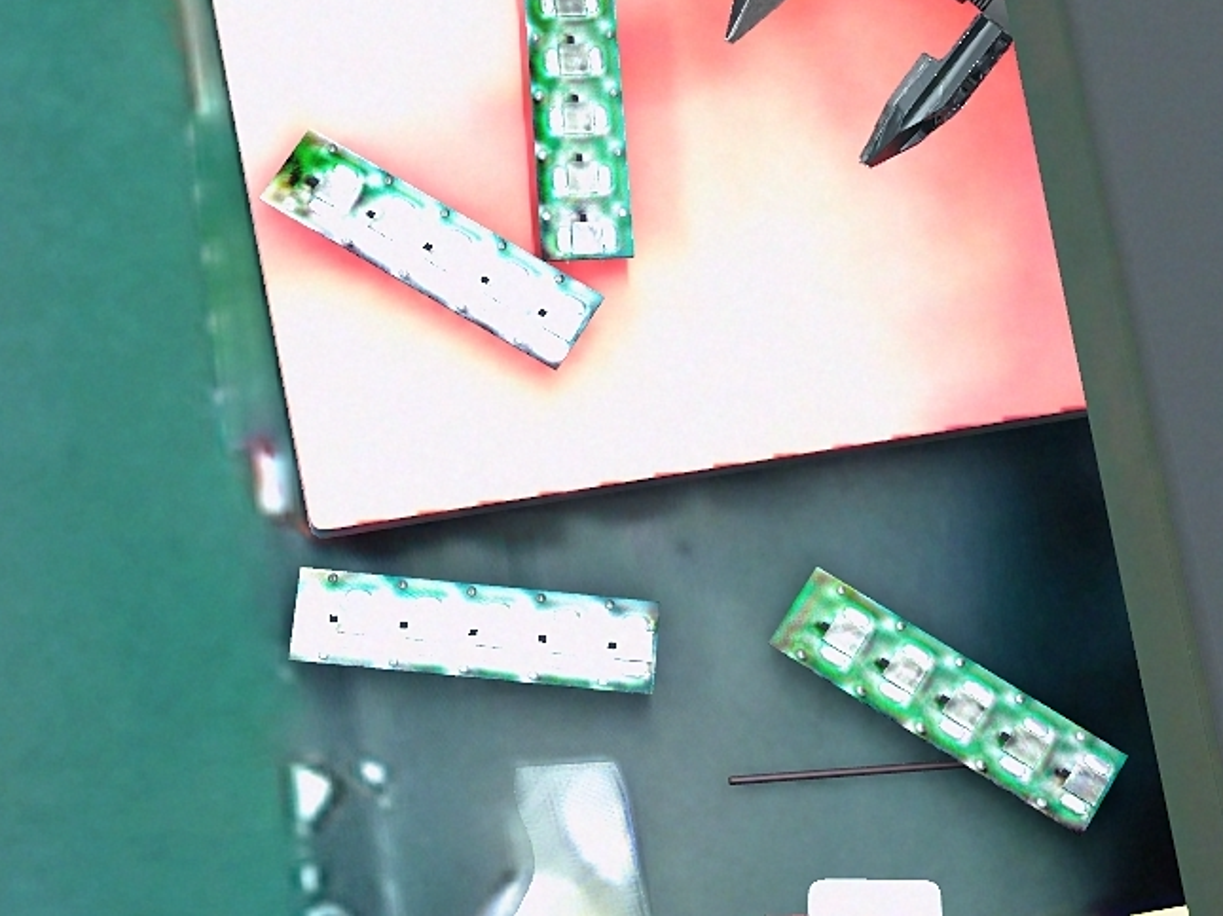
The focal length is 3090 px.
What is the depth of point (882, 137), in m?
1.262
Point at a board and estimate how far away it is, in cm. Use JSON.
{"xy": [437, 266], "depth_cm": 136.1}
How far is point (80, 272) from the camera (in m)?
1.391
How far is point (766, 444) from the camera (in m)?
1.367
